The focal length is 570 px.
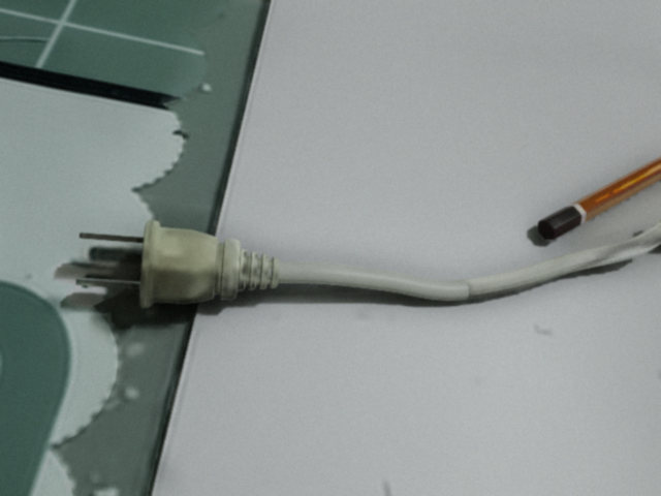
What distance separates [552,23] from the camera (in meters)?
0.246

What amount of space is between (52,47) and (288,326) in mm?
128

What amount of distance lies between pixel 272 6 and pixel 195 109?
0.058 meters

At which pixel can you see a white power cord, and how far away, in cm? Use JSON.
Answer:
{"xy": [193, 253], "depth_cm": 14.5}

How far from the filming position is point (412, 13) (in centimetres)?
23.3

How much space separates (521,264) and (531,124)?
62 mm

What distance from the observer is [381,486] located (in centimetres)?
14.0

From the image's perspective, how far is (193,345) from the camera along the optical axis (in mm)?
150

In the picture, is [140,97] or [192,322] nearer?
[192,322]

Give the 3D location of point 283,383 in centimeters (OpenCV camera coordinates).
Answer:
(-1.2, 3.5, 14.9)

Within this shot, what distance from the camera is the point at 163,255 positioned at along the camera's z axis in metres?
0.144

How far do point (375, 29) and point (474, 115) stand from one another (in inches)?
2.09

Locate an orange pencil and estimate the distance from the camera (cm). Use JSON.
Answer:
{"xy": [573, 217], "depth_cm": 18.4}

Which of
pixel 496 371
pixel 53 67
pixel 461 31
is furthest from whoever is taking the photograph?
pixel 461 31

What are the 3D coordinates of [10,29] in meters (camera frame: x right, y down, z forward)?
(-0.109, -0.075, 0.196)

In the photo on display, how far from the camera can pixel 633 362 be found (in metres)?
0.170

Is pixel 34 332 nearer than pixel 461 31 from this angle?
Yes

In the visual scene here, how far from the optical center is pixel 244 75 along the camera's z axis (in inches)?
8.05

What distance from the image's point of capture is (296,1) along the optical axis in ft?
0.738
